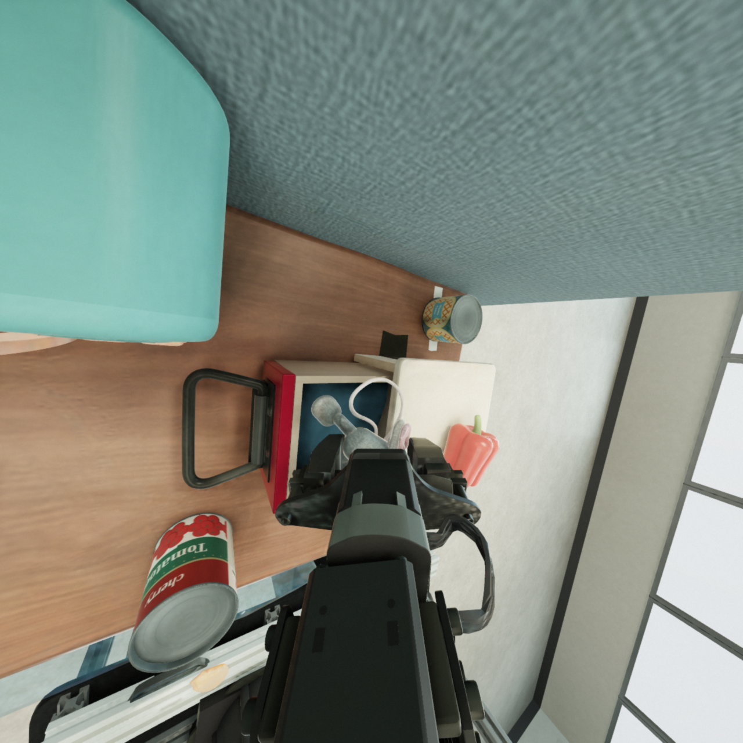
The box near (287, 390) is located 75 millimeters from the end effector's fingertips.
